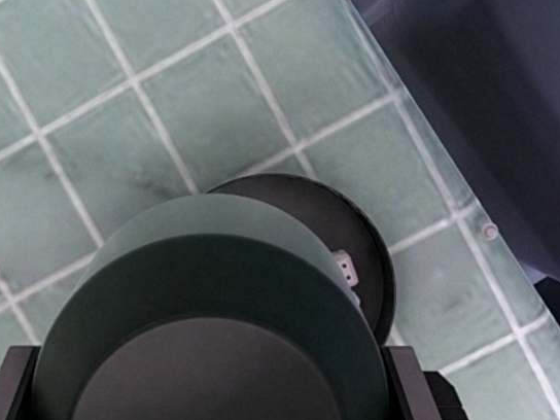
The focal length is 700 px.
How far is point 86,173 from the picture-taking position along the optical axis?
0.795 feet

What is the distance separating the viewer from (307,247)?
15.1cm

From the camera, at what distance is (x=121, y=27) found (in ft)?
0.78

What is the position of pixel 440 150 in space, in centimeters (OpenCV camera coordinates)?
(5.6, -2.1, 25.1)

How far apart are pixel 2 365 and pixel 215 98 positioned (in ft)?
0.43

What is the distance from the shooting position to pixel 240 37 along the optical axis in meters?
0.24

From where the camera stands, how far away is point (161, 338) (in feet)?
0.38

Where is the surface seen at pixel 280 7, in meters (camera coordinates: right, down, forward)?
(0.000, -0.070, 0.240)

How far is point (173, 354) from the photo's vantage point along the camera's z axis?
117 millimetres

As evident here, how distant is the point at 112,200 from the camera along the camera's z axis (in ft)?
0.80

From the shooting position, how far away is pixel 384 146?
0.25 m

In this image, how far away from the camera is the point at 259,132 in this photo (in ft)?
0.80

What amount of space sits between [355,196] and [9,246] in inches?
4.91

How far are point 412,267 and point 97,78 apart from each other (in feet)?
0.42

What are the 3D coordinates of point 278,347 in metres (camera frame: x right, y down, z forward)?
(0.000, 0.023, 0.118)
